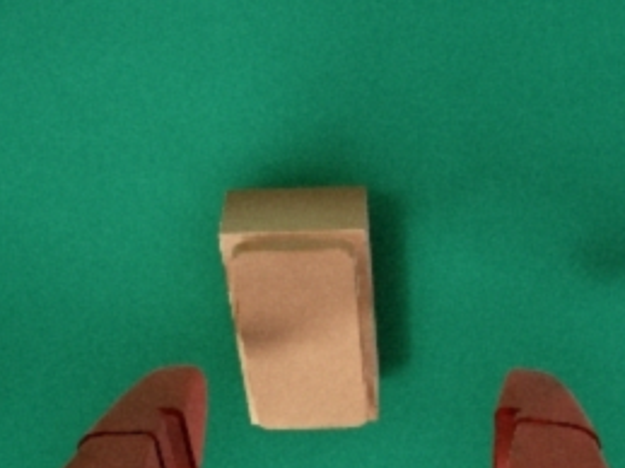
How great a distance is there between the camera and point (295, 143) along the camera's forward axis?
133 mm

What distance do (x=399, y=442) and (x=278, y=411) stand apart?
0.082 feet

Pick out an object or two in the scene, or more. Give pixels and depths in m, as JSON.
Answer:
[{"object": "beige toy brick", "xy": [310, 372], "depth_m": 0.144}]

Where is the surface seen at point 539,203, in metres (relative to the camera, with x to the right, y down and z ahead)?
(0.026, -0.003, 0.137)

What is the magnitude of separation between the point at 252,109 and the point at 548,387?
4.3 cm

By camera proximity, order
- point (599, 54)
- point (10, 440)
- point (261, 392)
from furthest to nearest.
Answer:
point (10, 440) → point (261, 392) → point (599, 54)

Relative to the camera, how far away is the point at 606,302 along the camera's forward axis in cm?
14.7

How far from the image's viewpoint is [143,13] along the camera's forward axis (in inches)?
4.86

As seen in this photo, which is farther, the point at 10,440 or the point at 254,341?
the point at 10,440

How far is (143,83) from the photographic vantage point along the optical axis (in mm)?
129

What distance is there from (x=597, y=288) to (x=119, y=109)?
60 mm

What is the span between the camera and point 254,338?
140 millimetres

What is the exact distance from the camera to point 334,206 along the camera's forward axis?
134 mm

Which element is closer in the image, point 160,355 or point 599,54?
point 599,54

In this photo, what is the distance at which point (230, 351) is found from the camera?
156 millimetres

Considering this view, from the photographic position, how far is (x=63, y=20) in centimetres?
12.4

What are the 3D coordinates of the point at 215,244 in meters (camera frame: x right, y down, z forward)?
(-0.011, 0.001, 0.144)

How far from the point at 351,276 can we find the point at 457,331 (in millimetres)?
24
